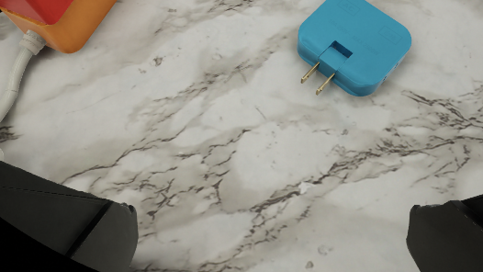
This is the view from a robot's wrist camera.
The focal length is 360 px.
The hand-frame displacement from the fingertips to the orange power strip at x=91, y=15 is 0.125 m to the left, 0.035 m up and 0.177 m forward.
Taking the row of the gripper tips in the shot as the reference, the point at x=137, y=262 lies below it.
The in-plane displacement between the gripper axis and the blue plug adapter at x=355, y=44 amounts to 0.056 m to the right and 0.020 m up.
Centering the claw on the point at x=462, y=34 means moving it 0.136 m to the right and 0.023 m up.
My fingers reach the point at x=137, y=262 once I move 0.077 m to the left, 0.090 m down and 0.070 m forward.
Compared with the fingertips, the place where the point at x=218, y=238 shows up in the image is lower.
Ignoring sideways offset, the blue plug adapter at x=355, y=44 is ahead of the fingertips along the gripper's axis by 0.149 m.
